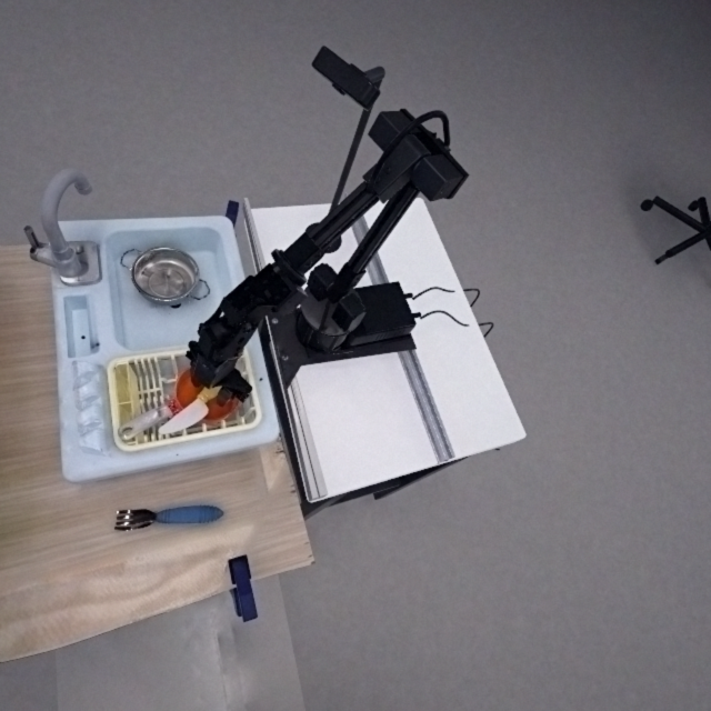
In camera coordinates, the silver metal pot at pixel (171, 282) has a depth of 78.3 centimetres.
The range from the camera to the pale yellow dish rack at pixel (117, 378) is 63.7 centimetres.
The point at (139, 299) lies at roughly 75.8 centimetres from the camera.
